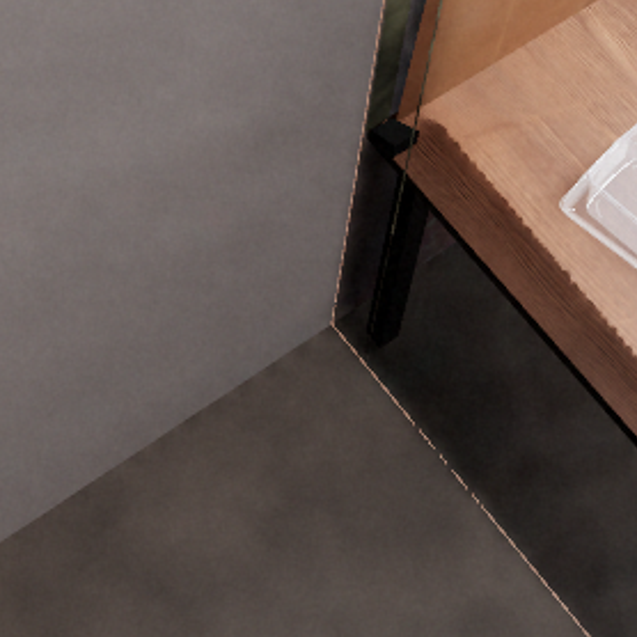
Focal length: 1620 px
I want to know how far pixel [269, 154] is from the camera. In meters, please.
2.57 m
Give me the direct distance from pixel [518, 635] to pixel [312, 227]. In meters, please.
0.90 m
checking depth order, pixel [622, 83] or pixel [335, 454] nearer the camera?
pixel [622, 83]
